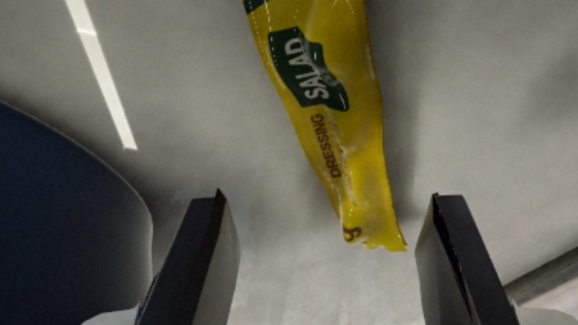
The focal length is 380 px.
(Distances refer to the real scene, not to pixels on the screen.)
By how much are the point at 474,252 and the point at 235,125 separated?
0.231 ft

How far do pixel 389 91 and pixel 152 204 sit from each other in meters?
0.106

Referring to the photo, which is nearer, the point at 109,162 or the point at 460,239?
the point at 460,239

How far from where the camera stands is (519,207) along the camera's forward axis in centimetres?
12.0

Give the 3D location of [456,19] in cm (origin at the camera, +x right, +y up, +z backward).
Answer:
(3.3, 2.8, -7.2)

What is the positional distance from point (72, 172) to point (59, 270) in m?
0.031

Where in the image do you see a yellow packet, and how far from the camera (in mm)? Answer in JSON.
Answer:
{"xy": [312, 59], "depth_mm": 72}

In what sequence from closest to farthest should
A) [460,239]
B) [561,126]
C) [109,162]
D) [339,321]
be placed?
1. [460,239]
2. [561,126]
3. [109,162]
4. [339,321]

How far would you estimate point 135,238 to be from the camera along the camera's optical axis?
0.130m

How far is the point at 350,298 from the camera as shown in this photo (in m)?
0.223

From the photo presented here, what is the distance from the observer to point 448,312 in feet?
0.210

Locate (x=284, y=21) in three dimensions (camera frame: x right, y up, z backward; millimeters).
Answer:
(0, 27, -75)

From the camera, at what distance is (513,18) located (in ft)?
0.230

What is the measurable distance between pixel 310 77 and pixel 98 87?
2.22 inches

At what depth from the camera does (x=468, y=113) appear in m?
0.091

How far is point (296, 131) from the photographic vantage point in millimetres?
103

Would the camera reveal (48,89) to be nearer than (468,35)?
No

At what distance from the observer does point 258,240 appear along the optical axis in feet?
0.555
